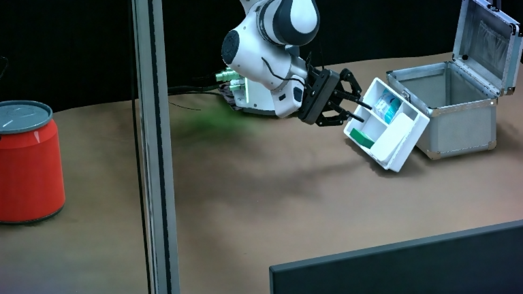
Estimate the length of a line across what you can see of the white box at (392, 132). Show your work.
True size: about 11.7 cm
Edges: (376, 160), (404, 114)
Size in the image = sqrt((404 - 376)^2 + (160 - 114)^2) = 54 px
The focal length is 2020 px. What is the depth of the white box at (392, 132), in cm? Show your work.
Distance from the camera = focal length * true size / size in the image = 2020 * 11.7 / 54 = 437.7 cm
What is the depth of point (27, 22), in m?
4.589
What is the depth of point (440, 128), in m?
4.299
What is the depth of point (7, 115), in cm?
411.0
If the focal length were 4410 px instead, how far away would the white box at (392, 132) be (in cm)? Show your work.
Distance from the camera = focal length * true size / size in the image = 4410 * 11.7 / 54 = 955.5 cm
